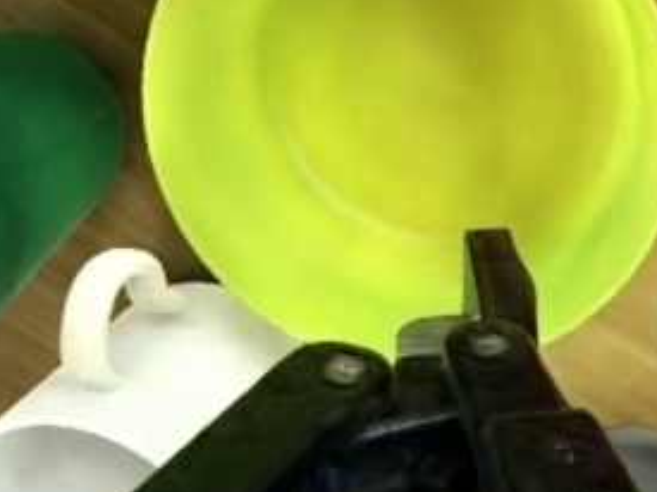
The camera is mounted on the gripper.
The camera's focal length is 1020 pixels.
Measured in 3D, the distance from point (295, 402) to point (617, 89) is 0.162 meters.
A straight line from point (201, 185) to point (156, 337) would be 0.046 meters long.
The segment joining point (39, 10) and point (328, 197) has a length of 0.095 meters.
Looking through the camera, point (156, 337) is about 0.273 meters away.
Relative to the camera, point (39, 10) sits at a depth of 0.293 meters.
